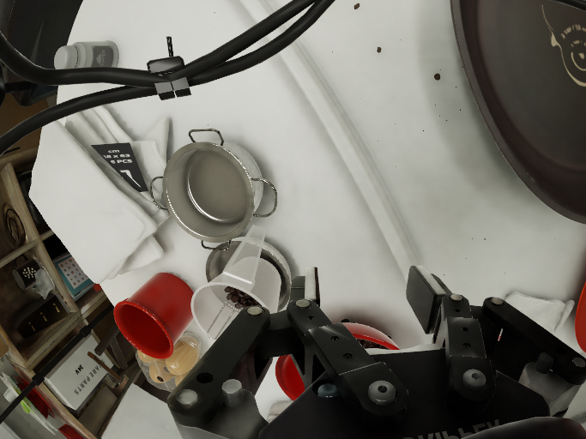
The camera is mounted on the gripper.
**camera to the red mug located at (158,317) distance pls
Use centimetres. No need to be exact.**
Approximately 31 cm.

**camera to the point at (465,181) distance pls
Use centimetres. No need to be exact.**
Approximately 24 cm.

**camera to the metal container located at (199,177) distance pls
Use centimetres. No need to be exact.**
Approximately 30 cm.

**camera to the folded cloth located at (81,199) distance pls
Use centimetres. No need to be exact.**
Approximately 27 cm.

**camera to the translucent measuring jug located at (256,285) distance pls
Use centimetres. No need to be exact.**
Approximately 27 cm.

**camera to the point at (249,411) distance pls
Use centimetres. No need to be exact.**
Approximately 7 cm.

